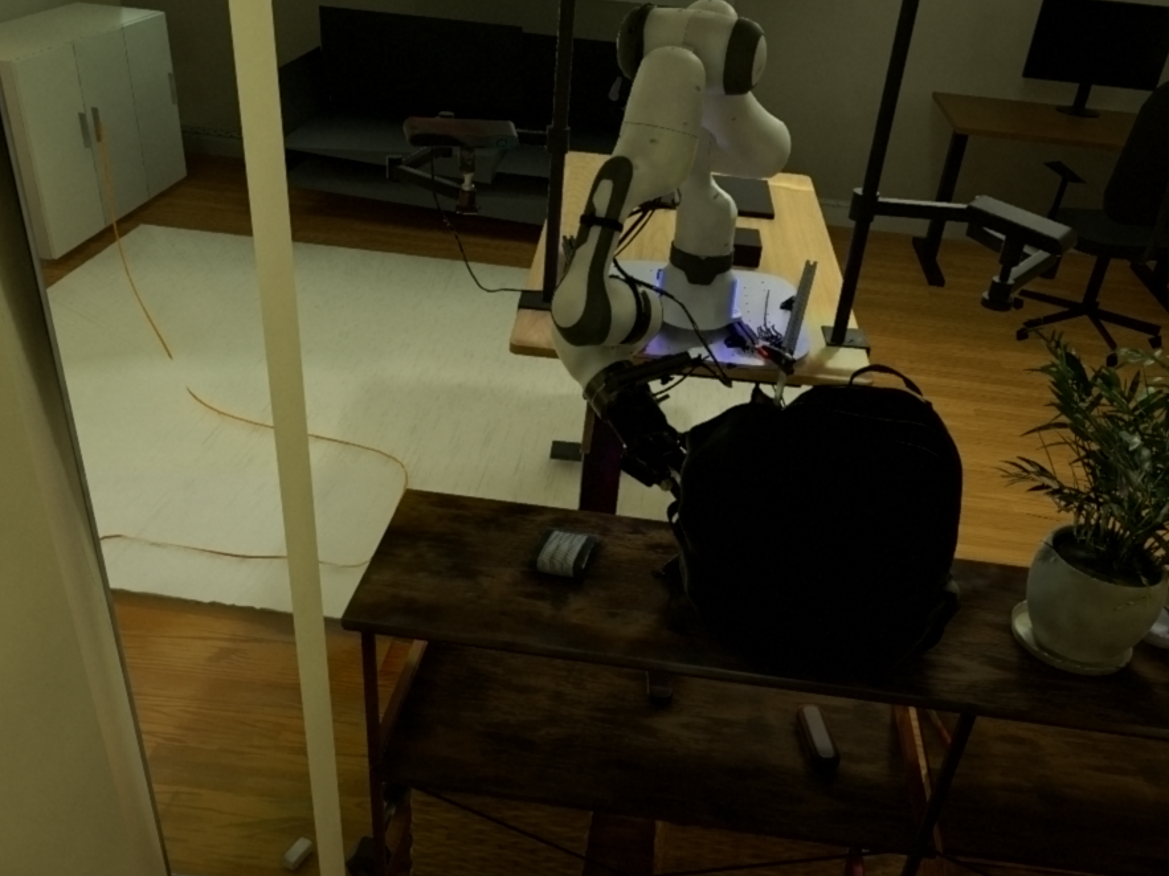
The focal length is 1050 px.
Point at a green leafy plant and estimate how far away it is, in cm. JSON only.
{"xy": [1070, 581], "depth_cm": 144.5}
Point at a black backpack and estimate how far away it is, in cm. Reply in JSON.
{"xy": [840, 559], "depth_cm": 133.1}
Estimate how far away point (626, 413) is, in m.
1.51
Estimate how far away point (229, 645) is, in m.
2.53
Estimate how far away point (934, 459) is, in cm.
126.3
